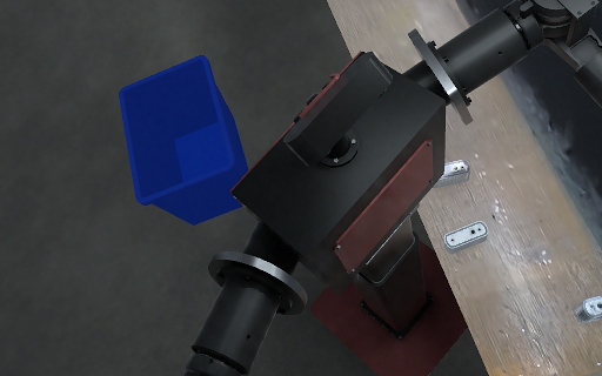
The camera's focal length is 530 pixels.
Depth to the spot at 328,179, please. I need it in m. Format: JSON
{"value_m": 0.778}
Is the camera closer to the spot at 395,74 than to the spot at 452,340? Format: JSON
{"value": true}
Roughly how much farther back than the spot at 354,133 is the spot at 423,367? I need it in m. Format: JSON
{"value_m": 1.004}
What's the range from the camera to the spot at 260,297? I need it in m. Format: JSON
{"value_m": 0.788}
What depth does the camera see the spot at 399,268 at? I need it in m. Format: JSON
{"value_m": 1.225}
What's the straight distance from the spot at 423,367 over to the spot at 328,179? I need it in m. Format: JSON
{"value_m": 1.251}
